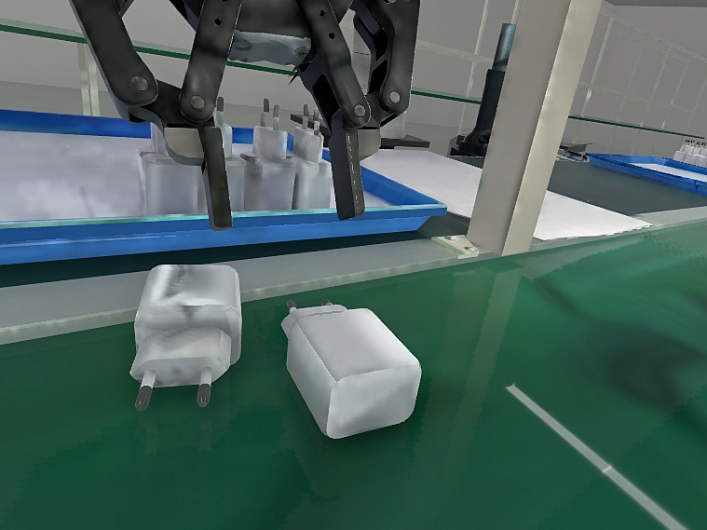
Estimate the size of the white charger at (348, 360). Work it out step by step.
Physical span ~ 4.9 cm
Edges: (291, 375), (404, 346)
Apparent span = sqrt((404 - 291)**2 + (375 - 346)**2) = 117 px
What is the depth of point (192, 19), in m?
0.176
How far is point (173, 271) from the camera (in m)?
0.203
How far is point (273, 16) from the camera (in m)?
0.179
